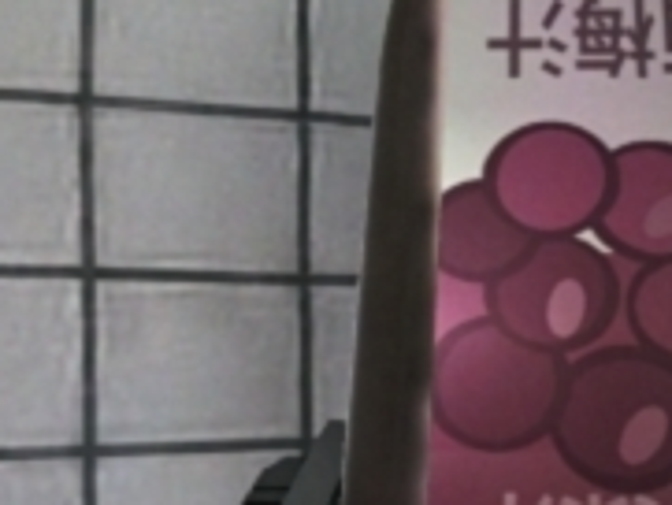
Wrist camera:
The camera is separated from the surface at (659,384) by 11.4 centimeters.
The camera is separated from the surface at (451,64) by 13.8 centimeters.
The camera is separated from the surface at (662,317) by 11.8 centimeters.
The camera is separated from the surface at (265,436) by 26.3 centimeters.
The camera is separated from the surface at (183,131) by 26.9 centimeters.
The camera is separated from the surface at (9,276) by 25.6 centimeters.
